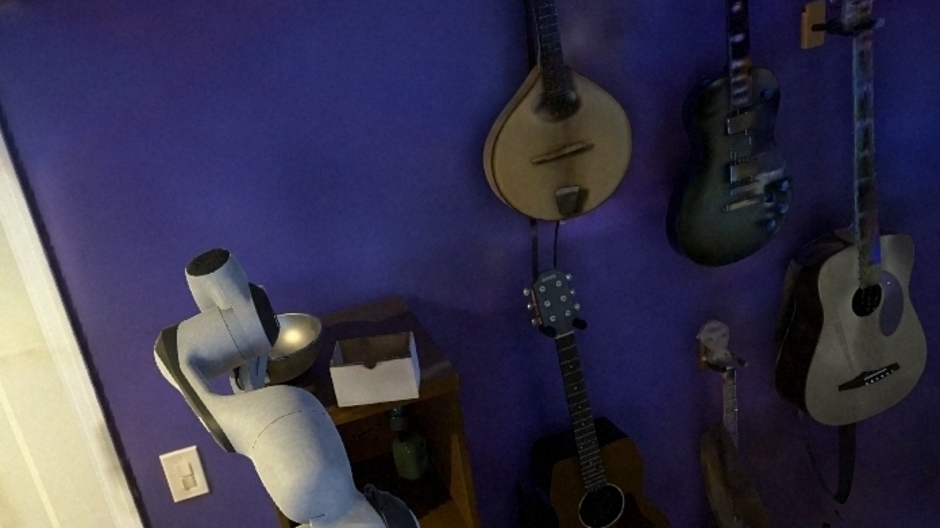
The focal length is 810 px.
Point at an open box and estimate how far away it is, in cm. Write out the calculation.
Location: (389, 380)
Edge pixels: (331, 374), (418, 364)
Span in pixels = sqrt((418 - 331)**2 + (374 - 364)**2) = 88 px
Physical span ~ 15.2 cm
Distance from the camera = focal length * physical span / span in pixels = 810 * 15.2 / 88 = 139.9 cm
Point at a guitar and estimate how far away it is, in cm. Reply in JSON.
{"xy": [842, 296], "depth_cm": 195.4}
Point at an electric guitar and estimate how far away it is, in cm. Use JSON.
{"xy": [725, 165], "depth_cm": 178.4}
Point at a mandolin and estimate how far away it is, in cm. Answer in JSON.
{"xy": [561, 162], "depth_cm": 172.6}
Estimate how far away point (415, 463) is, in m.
1.76
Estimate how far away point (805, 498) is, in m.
2.42
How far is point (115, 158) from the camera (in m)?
1.57
